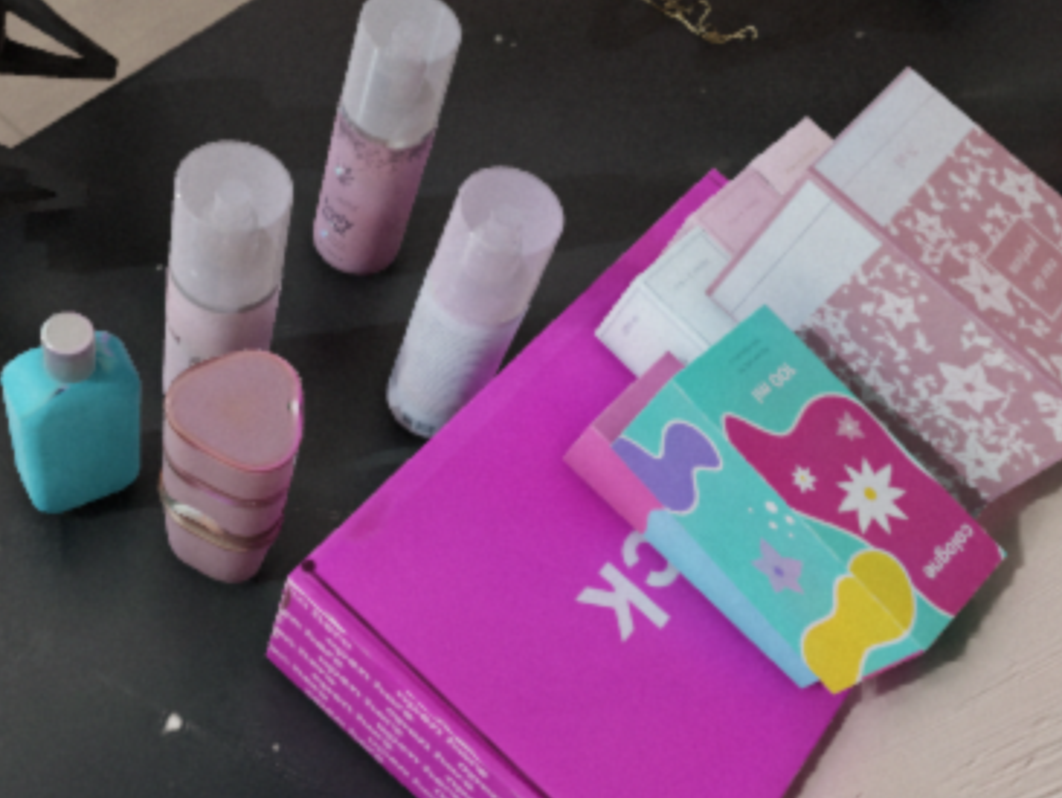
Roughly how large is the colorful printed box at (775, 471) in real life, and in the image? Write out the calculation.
Physical span ≈ 13.8 cm
Edge pixels: (679, 371), (934, 638)
Apparent span = √((934 - 679)² + (638 - 371)²) = 369 px
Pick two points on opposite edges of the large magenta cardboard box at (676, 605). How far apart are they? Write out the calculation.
Physical span ≈ 21.7 cm
Edge pixels: (475, 396), (813, 748)
Apparent span = √((813 - 475)² + (748 - 396)²) = 488 px
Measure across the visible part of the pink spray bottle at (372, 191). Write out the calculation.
Physical span ≈ 4.9 cm
Edge pixels: (325, 179), (412, 203)
Apparent span = √((412 - 325)² + (203 - 179)²) = 90 px
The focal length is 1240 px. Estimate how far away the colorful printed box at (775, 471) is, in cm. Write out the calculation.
Depth = focal length × physical span / apparent span = 1240 × 13.8 / 369 = 46.4 cm
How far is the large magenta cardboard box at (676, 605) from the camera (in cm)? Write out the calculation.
Depth = focal length × physical span / apparent span = 1240 × 21.7 / 488 = 55.1 cm
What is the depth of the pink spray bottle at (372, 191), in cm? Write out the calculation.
Depth = focal length × physical span / apparent span = 1240 × 4.9 / 90 = 67.5 cm
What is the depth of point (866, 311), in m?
0.517
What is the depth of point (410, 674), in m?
0.506
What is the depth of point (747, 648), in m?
0.556
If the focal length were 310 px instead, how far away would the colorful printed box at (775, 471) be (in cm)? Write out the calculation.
Depth = focal length × physical span / apparent span = 310 × 13.8 / 369 = 11.6 cm
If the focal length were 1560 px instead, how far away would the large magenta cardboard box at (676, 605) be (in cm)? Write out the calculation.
Depth = focal length × physical span / apparent span = 1560 × 21.7 / 488 = 69.4 cm
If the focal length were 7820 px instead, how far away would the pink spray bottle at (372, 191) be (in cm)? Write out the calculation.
Depth = focal length × physical span / apparent span = 7820 × 4.9 / 90 = 425.8 cm
